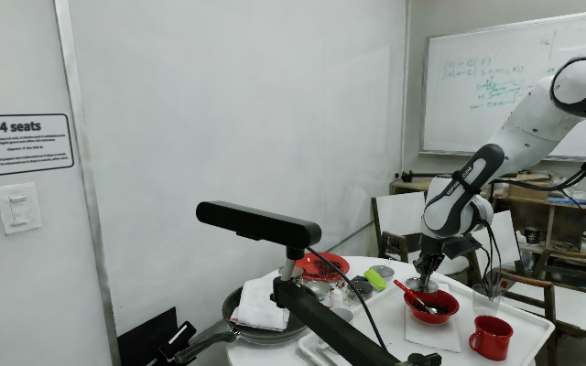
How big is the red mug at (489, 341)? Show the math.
Actual size ≈ 11.5 cm
Edge pixels: (485, 357), (497, 317)
Size in pixels = √((497 − 485)² + (357 − 317)²) = 42 px
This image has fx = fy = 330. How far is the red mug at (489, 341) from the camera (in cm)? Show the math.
Distance = focal length × actual size ÷ size in pixels = 330 × 11.5 ÷ 42 = 90.4 cm
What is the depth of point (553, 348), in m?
1.46
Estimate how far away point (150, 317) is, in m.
1.07
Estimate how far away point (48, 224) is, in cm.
82.5
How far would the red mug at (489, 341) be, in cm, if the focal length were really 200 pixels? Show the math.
Distance = focal length × actual size ÷ size in pixels = 200 × 11.5 ÷ 42 = 54.8 cm
